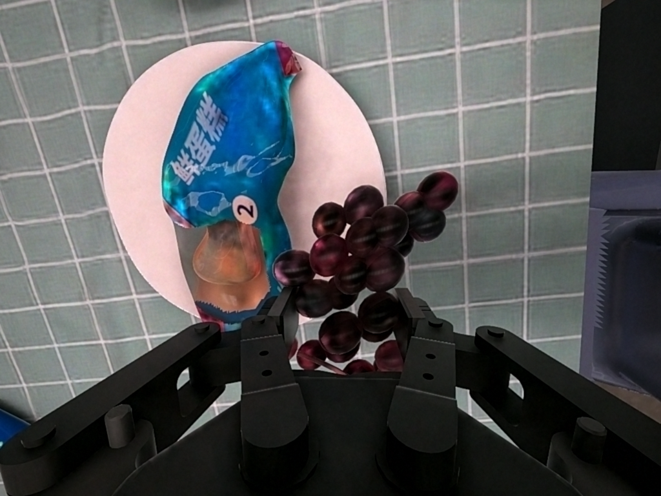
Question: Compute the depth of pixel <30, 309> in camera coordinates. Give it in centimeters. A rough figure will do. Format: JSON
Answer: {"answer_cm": 28}

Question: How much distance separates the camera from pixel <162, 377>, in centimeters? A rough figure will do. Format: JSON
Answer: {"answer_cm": 8}

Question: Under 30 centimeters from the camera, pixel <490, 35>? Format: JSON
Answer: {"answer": true}

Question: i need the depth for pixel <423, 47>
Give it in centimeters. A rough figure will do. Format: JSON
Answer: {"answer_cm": 21}

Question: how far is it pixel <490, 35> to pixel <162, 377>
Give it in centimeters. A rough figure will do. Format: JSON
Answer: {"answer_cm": 27}

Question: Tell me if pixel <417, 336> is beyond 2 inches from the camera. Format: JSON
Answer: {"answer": true}

